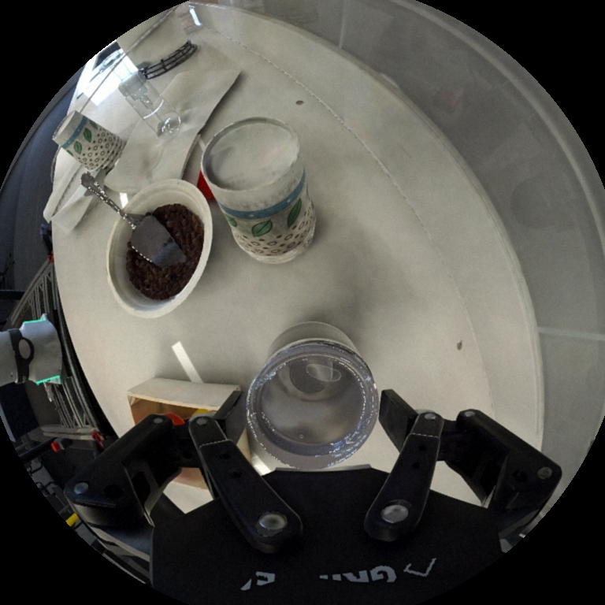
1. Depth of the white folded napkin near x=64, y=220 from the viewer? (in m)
0.211 metres.
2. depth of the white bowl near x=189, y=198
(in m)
0.203 metres.
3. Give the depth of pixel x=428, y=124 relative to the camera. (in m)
0.141 metres.
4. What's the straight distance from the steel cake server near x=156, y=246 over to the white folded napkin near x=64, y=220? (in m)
0.265 metres.
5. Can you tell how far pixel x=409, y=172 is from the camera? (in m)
0.212 metres.
